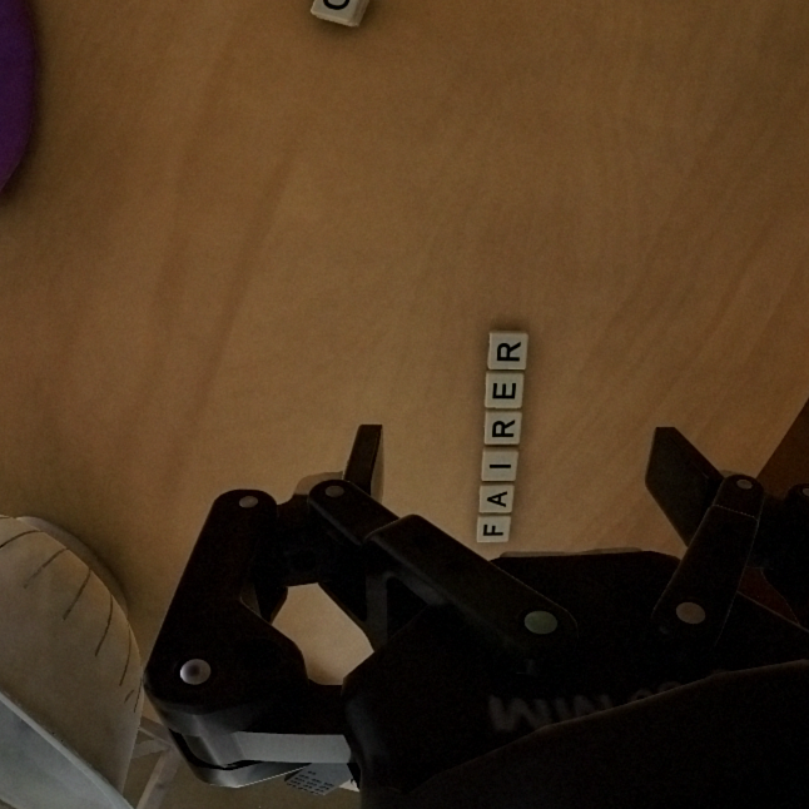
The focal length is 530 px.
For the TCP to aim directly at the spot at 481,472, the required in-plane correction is 0 millimetres to the left and 64 millimetres down.
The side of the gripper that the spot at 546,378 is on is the right.
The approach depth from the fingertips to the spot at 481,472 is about 88 millimetres.
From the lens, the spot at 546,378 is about 259 millimetres away.
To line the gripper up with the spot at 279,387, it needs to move 104 millimetres to the left.
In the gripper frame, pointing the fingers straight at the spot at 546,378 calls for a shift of 31 millimetres to the right and 12 millimetres down.
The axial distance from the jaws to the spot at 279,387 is 90 millimetres.
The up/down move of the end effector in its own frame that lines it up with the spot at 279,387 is 17 millimetres down.
